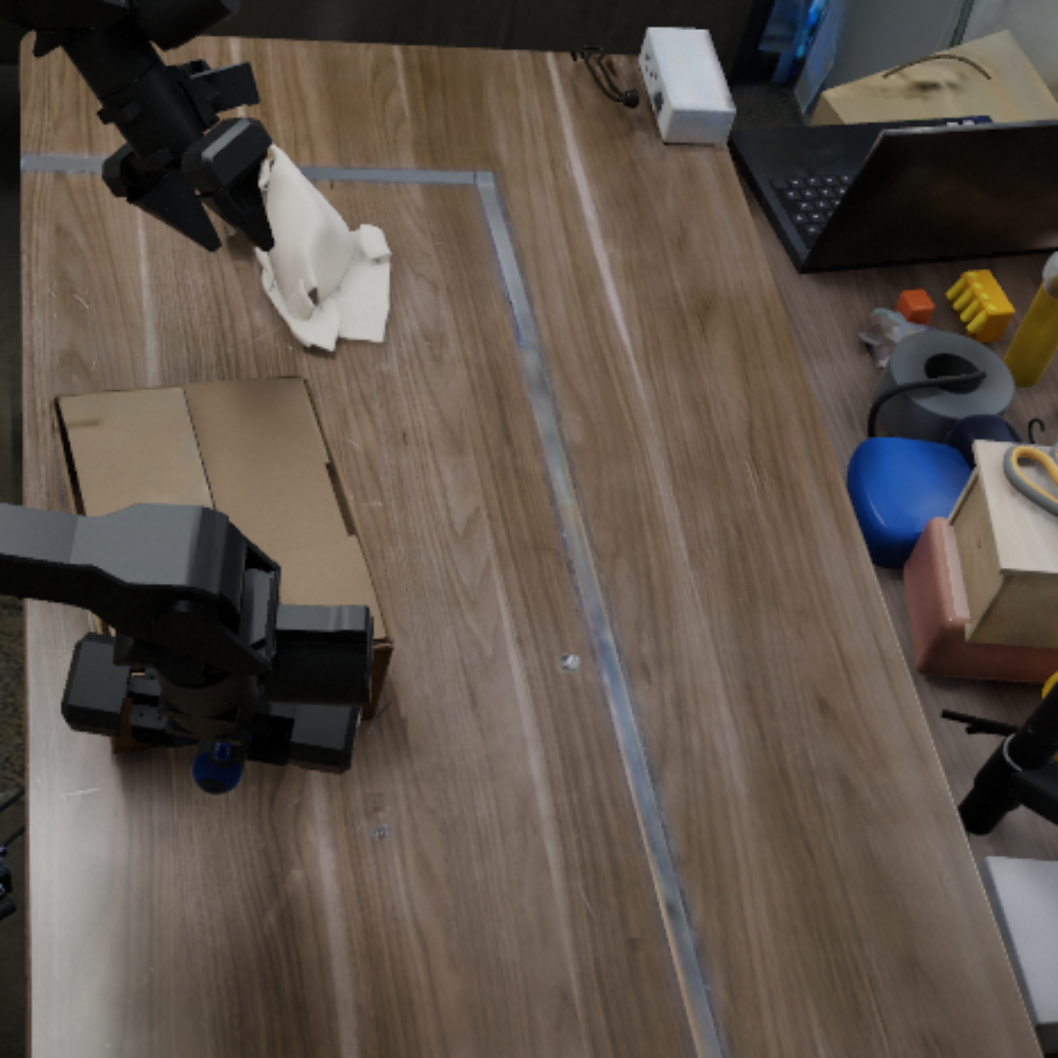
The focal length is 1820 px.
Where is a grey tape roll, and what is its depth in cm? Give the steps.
Position in the image: (929, 372)
Opposite edges: (877, 383), (1014, 392)
Apparent span = √((1014 − 877)² + (392 − 383)²) = 137 px
Physical span ≈ 13.5 cm
Distance = focal length × physical span ÷ apparent span = 1820 × 13.5 ÷ 137 = 179.3 cm
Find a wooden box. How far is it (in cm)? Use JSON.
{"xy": [1022, 596], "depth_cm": 154.8}
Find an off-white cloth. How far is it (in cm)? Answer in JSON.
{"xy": [327, 286], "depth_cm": 169.5}
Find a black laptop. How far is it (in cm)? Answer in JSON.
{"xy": [896, 207], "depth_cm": 188.5}
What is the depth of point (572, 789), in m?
1.433
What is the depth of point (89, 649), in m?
1.155
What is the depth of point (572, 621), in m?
1.531
